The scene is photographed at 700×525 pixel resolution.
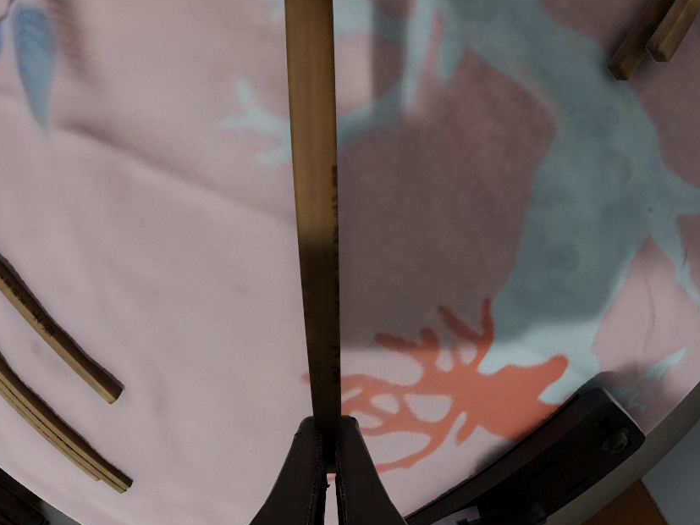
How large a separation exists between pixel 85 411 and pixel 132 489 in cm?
6.3

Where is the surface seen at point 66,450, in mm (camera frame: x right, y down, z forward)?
(-150, 101, 149)

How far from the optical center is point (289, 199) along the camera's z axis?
11.0cm

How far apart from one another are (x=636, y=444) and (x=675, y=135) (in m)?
0.151

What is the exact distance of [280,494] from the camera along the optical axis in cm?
6.3

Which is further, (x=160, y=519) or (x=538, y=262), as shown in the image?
(x=160, y=519)

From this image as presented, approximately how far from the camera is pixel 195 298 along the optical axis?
0.121 m

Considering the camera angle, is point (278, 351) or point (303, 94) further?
point (278, 351)

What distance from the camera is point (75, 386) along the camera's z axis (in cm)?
13.7

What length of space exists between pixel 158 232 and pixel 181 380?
0.061 metres

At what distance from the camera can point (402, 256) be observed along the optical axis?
0.120 metres

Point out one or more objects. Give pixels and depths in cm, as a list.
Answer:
- brown wooden stick (321, 168): 5.7 cm

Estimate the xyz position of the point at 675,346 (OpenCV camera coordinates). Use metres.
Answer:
(0.163, 0.041, 0.141)

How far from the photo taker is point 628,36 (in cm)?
8.9

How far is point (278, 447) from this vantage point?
150 mm

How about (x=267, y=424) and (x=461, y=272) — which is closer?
(x=461, y=272)

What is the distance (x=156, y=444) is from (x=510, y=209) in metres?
0.179

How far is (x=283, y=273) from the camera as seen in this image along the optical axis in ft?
0.389
